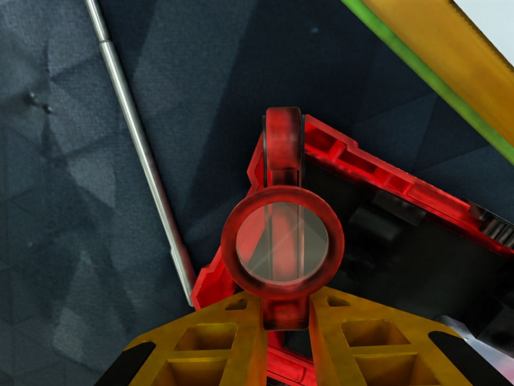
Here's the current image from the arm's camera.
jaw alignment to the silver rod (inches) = left by 2.5 and up by 2.7
